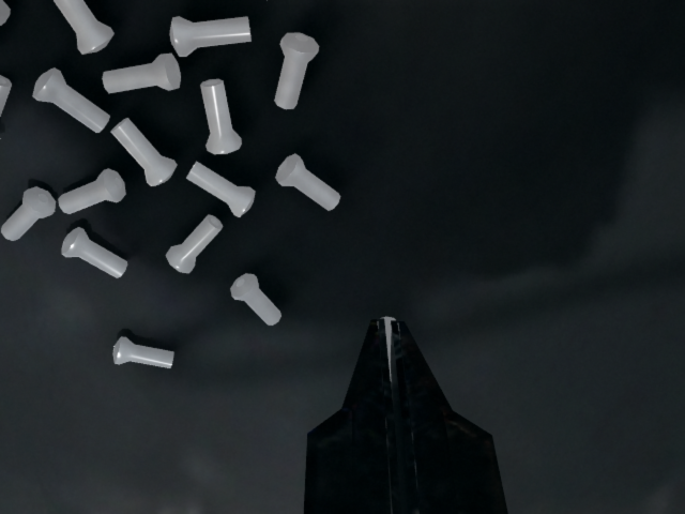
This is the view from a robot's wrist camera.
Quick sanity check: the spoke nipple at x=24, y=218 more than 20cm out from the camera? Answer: no
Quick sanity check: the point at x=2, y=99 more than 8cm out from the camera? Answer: yes
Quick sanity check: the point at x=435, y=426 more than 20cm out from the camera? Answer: no
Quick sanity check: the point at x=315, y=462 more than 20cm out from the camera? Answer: no
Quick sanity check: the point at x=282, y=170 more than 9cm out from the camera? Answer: yes
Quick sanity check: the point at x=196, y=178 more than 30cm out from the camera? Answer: no
